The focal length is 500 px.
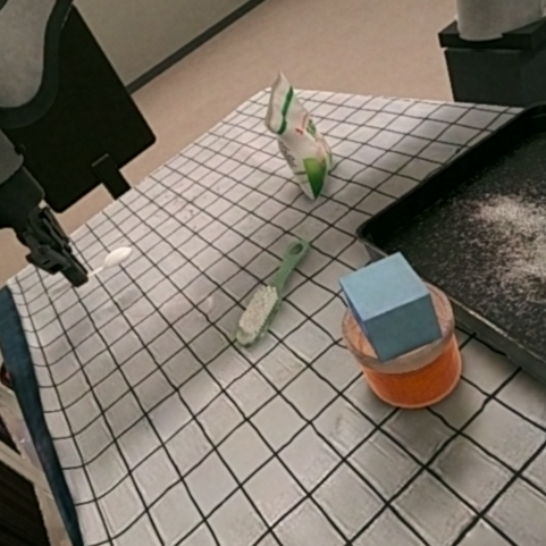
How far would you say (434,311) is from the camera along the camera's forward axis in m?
0.348

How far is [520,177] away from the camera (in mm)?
548

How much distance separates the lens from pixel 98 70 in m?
1.402

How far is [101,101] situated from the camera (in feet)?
4.706

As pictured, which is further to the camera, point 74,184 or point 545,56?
point 74,184

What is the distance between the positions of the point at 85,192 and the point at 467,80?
1109 mm

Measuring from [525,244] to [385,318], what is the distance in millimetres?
221

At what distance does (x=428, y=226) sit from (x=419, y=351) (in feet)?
0.724

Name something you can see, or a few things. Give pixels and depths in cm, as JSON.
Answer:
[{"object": "white food packet", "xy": [291, 132], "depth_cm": 61.7}, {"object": "light blue block", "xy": [386, 300], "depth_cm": 34.7}, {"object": "jar", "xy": [447, 371], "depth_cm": 39.3}, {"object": "green brush", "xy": [265, 308], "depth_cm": 54.3}]

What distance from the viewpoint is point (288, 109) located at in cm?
63.9

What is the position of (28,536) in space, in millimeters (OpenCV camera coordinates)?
(-489, 524, 1001)

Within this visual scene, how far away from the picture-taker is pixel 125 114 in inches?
58.62

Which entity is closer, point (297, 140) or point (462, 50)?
point (297, 140)

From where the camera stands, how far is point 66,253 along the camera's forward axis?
636mm

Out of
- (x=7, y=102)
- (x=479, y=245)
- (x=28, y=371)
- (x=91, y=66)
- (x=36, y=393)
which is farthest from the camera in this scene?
(x=91, y=66)

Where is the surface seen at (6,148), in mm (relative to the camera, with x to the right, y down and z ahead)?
(-300, -141, 545)

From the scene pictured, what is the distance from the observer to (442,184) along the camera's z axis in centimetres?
56.5

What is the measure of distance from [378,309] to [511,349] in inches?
5.07
